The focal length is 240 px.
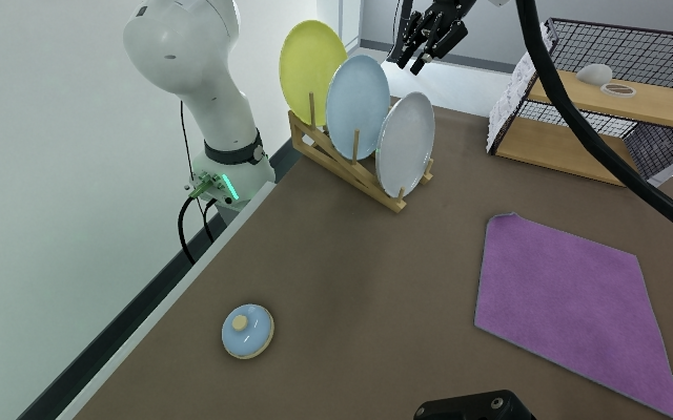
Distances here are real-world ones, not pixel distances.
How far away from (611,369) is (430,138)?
1.403 feet

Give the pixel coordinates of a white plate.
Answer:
[409,133]

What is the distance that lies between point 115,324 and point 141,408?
3.170ft

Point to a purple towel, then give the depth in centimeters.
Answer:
(584,313), 35.7 centimeters

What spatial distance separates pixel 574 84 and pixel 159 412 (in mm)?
908

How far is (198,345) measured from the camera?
0.33 metres

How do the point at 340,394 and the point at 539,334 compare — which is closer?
the point at 340,394

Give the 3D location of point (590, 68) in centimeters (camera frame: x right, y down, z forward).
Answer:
(54.0, -30.1, 51.7)

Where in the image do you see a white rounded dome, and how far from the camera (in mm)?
(588, 75), 517 mm

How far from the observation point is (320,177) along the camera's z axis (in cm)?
53.2

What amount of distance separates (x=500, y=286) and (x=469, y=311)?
2.73 inches

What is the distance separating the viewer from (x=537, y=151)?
571 millimetres

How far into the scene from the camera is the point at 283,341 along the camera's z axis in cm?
33.3

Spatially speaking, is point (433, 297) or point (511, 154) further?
point (511, 154)

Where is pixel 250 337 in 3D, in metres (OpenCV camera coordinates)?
(-0.107, 0.160, 0.304)

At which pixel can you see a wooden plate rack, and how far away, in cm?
[358,177], 49.2 cm

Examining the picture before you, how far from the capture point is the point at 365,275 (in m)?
0.39

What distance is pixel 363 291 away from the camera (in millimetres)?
377

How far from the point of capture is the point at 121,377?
306mm

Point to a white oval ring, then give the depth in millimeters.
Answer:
(620, 92), 486 millimeters

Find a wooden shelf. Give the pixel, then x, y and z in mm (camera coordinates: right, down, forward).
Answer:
(650, 111), at (586, -183, 454)

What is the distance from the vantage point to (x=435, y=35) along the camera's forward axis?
462 mm
